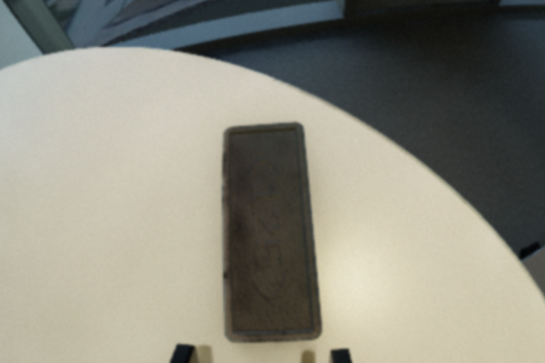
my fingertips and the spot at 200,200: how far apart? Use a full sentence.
The straight-line distance between the gripper tips and the spot at 200,200 is 0.125 meters.

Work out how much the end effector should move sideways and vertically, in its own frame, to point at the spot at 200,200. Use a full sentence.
To line the gripper up with the spot at 200,200 in its own frame, it should move 0.046 meters left and 0.026 meters up.

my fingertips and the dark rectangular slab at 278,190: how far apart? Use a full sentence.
The straight-line distance between the gripper tips and the dark rectangular slab at 278,190 is 0.097 meters.

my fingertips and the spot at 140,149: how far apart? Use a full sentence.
The straight-line distance between the gripper tips and the spot at 140,149 is 0.178 meters.

